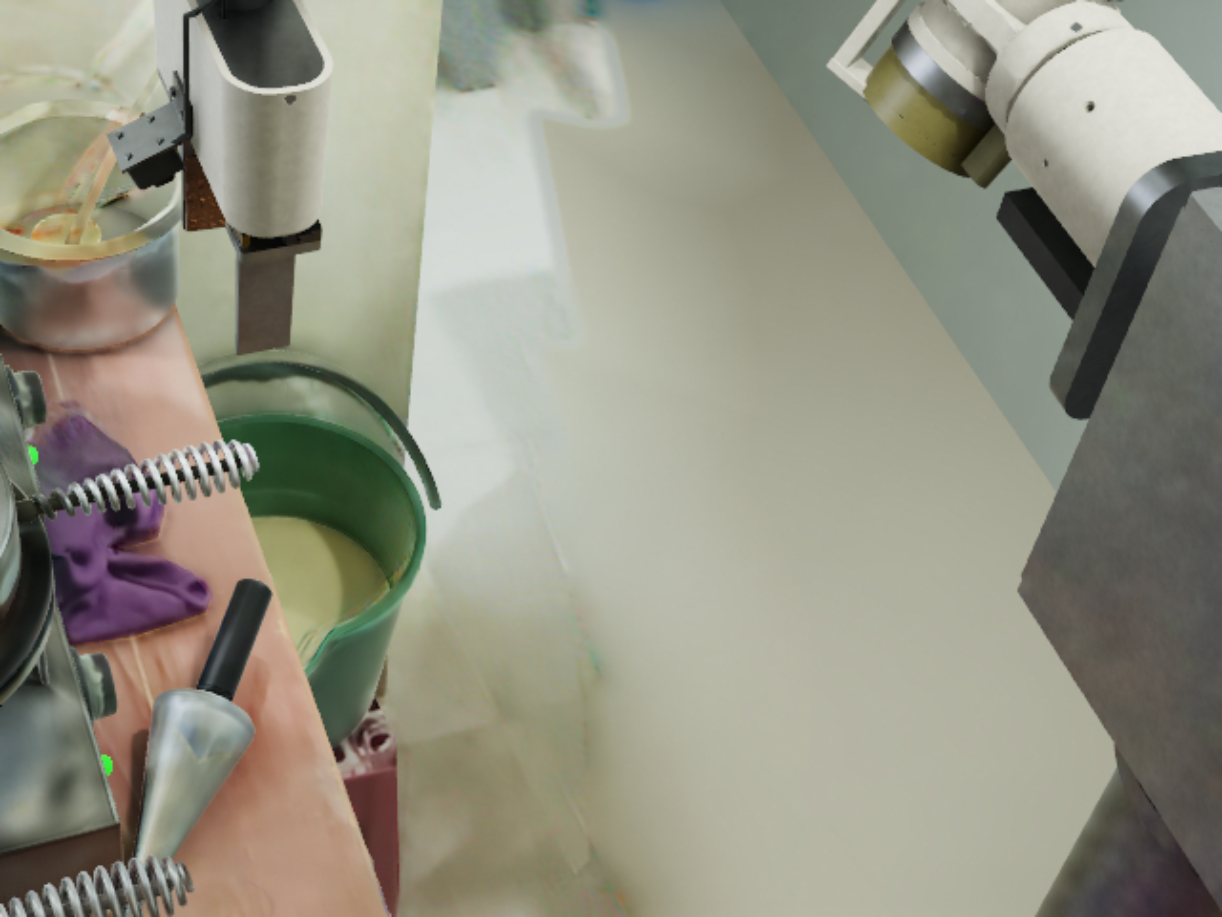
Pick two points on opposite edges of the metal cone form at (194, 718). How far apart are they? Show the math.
Physical size ≈ 6.3 cm
Endpoints: (160, 695), (244, 752)
Apparent size = √((244 - 160)² + (752 - 695)²) = 102 px
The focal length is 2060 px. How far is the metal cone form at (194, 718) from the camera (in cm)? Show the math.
Depth = focal length · physical size / apparent size = 2060 · 6.3 / 102 = 127.2 cm
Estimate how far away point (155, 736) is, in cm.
127.3
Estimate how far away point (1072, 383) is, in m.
0.991
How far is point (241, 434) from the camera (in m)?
2.054
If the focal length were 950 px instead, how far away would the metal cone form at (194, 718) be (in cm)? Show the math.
Depth = focal length · physical size / apparent size = 950 · 6.3 / 102 = 58.7 cm
